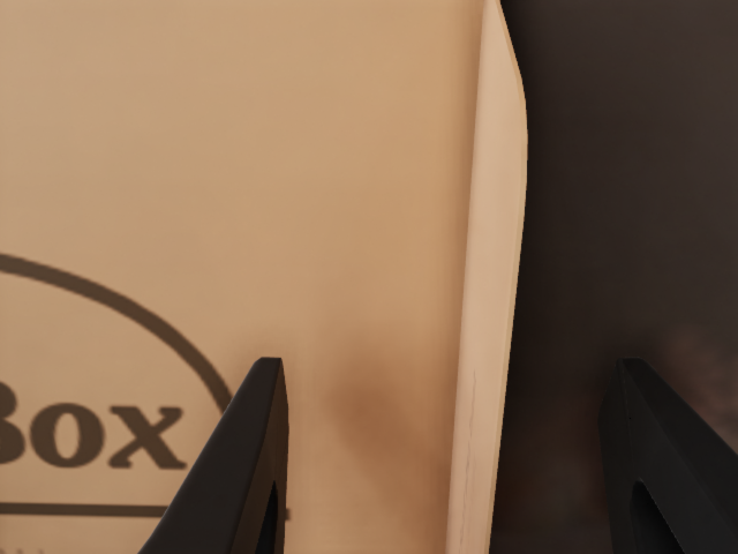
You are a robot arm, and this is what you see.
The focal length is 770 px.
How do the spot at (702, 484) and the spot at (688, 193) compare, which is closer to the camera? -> the spot at (702, 484)
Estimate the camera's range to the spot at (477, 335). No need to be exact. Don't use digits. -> nine centimetres
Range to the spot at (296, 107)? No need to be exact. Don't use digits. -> ten centimetres
